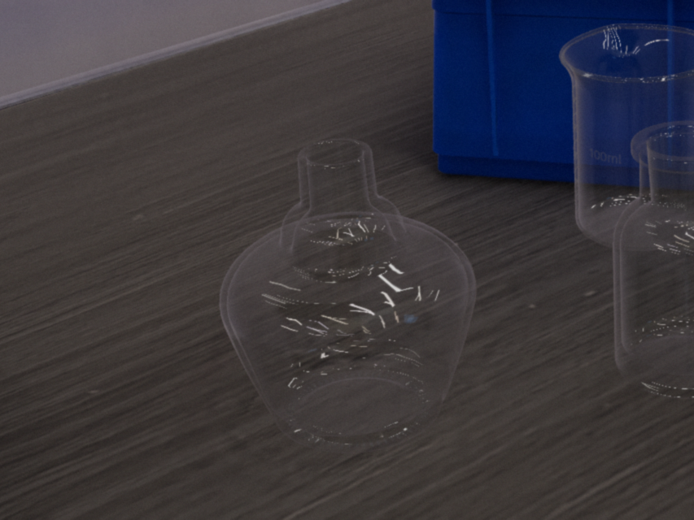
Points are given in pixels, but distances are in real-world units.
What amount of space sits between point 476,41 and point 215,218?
125mm

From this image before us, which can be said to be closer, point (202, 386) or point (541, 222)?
point (202, 386)

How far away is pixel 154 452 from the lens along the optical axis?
54.1 centimetres

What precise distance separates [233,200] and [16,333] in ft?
0.410

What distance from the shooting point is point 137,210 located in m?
0.708

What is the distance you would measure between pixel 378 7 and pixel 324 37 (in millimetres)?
50

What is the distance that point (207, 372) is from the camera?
1.915ft

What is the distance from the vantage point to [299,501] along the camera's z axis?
1.675 ft

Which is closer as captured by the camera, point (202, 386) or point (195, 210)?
point (202, 386)

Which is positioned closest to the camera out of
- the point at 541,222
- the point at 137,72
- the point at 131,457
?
the point at 131,457

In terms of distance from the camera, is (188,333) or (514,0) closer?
(188,333)

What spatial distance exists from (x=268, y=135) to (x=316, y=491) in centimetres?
28.4

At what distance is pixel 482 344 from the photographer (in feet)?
1.922

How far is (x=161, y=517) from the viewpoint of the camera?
0.509 m

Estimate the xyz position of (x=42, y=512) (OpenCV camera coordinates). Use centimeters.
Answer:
(-9.0, 7.5, 51.7)

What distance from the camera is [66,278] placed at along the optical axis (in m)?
0.657

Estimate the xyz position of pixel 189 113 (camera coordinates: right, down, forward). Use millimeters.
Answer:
(-73, -68, 802)

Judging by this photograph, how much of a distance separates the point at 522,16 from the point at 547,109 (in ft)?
0.126

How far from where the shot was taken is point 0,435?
55.8 cm

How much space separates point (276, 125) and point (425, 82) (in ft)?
0.261

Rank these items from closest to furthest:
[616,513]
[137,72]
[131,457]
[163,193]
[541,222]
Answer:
[616,513] < [131,457] < [541,222] < [163,193] < [137,72]

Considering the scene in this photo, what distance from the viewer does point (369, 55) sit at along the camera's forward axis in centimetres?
85.2

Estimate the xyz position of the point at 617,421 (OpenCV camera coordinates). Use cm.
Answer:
(8.3, 5.0, 53.6)
